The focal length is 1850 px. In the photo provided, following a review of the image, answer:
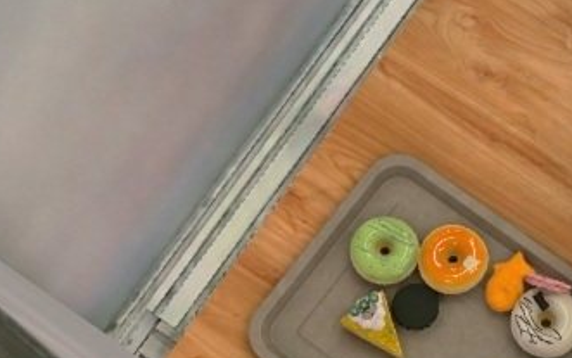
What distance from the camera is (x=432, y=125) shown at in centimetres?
192.5

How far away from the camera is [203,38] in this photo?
68.59 inches

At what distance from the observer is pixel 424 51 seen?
1.95 m

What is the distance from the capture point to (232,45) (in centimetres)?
181.9

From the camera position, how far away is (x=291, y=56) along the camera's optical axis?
1.99 meters

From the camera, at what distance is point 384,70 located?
194.9cm

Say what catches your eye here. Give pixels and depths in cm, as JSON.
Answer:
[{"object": "white toy donut", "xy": [538, 306], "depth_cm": 182.4}, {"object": "yellow toy cake", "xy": [372, 306], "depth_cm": 183.3}, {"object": "orange round toy sweet", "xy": [438, 258], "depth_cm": 184.8}]

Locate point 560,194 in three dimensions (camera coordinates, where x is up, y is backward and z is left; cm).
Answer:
(-1.6, -188.7, -27.8)

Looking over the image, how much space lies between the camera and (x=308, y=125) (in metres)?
1.96

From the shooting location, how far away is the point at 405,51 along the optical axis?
1.95m

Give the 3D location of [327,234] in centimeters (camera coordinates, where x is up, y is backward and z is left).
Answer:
(-5.6, -189.0, -4.2)
